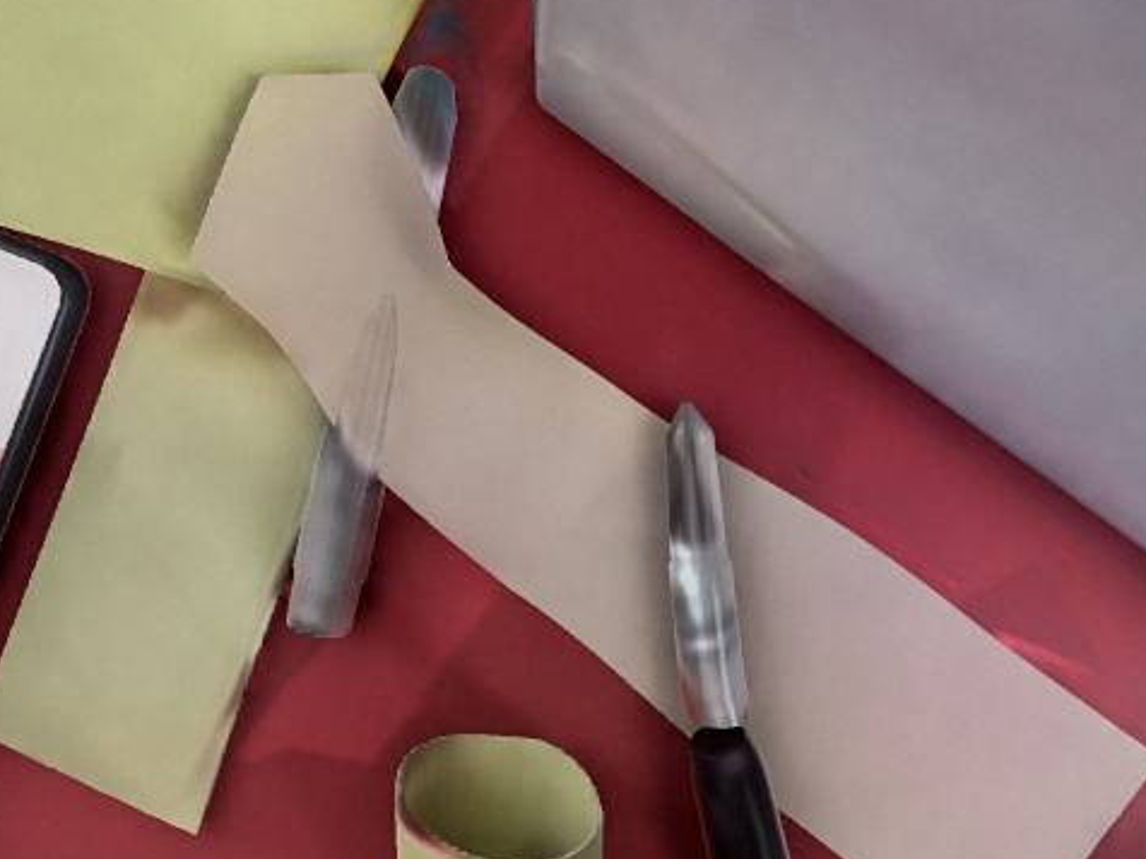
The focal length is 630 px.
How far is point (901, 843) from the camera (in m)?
0.128
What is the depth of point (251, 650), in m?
0.129
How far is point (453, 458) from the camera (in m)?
0.126
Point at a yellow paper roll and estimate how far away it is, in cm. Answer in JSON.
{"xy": [514, 814], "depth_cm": 13.1}
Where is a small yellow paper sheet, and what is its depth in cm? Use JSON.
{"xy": [201, 431], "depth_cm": 13.0}
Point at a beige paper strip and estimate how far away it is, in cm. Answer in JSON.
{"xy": [480, 378], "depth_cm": 12.5}
